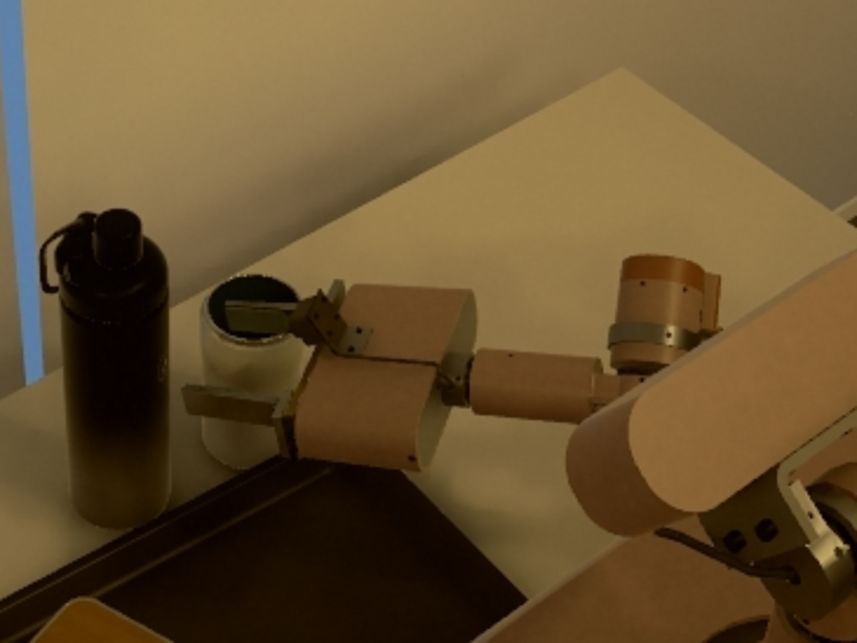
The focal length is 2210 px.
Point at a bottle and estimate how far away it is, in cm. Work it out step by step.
Pixel: (111, 360)
Edge pixels: (65, 411), (170, 409)
Size in the image = √((170 − 65)² + (411 − 409)²) = 105 px
True size ≈ 7.2 cm
Depth = focal length × true size / size in the image = 2210 × 7.2 / 105 = 151.5 cm
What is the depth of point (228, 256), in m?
1.954
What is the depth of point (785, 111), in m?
2.543
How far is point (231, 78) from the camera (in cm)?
182.3
